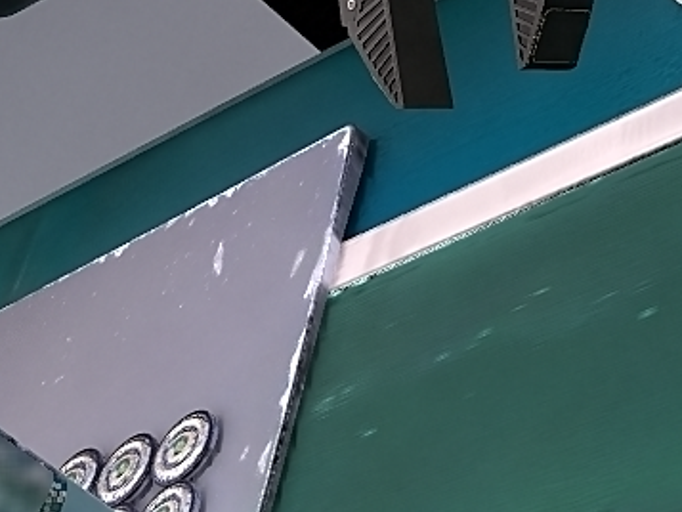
### What distance separates point <178, 151> from the camera? Report lengths in feet.
5.5 ft.

### Can you estimate how far point <266, 149> is from point <35, 304>? Report lengths in feet.
0.6 ft.

### Depth to point <209, 178>, please. Report lengths in feet.
5.3 ft.

